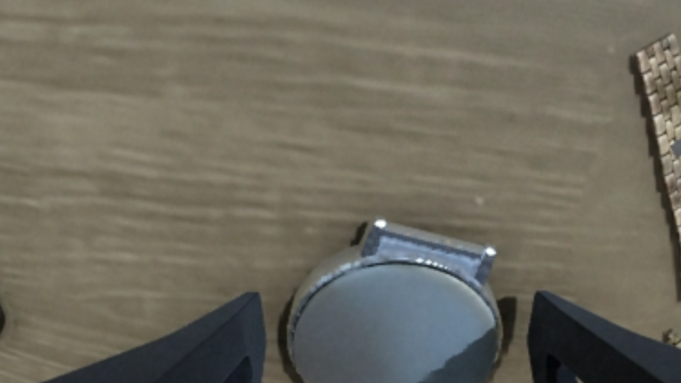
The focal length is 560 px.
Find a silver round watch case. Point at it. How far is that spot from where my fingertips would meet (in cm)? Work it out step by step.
Where the fingertips would meet: pixel (397, 317), depth ≈ 11.7 cm
Silver round watch case: pixel (431, 354), depth ≈ 11.7 cm
Ahead = object depth − fingertip depth = 11.7 − 11.7 = 0.0 cm
Right of the fingertips ≈ 0.7 cm
Down from the fingertips ≈ 0.8 cm
Distance = √(ahead² + right² + down²) = √(0.0² + 0.7² + 0.8²) = 1.1 cm
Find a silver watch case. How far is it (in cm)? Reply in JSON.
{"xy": [414, 249], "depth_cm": 11.2}
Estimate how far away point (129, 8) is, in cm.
9.9
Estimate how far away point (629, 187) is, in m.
0.115
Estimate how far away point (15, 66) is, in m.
0.102
